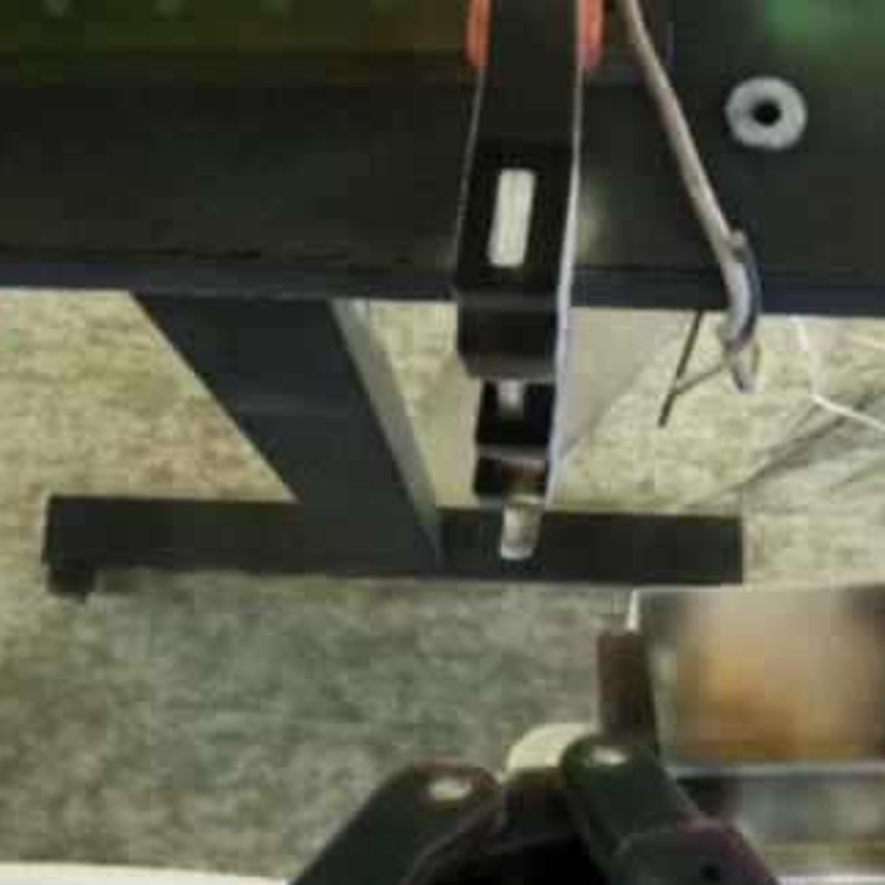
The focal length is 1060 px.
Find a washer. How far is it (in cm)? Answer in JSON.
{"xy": [779, 135], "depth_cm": 25.3}
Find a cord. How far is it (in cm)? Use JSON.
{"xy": [711, 223], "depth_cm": 22.8}
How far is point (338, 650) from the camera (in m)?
0.961
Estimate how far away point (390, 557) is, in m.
0.881
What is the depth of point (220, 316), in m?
0.437
